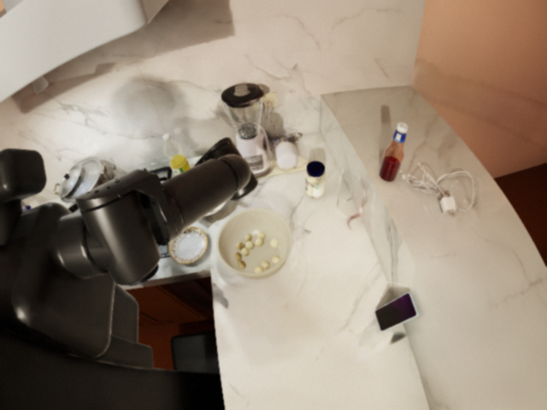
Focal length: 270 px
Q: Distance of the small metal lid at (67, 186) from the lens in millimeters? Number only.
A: 948
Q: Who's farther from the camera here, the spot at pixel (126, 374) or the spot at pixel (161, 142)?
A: spot at pixel (161, 142)
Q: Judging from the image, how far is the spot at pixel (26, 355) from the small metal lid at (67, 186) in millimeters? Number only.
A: 984
